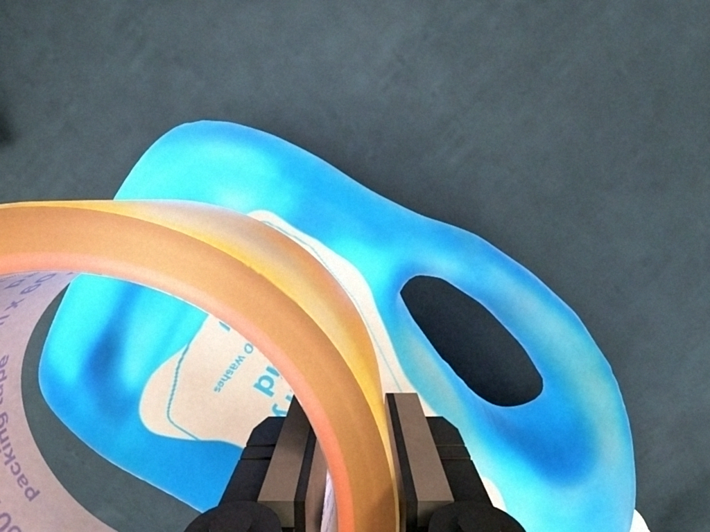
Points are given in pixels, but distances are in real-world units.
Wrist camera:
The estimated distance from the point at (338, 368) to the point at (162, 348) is 9.8 cm.
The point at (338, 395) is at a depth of 6.6 cm.
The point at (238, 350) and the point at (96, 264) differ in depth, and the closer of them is the point at (96, 264).
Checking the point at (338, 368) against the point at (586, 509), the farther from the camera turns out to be the point at (586, 509).
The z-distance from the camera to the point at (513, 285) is 16.3 cm.
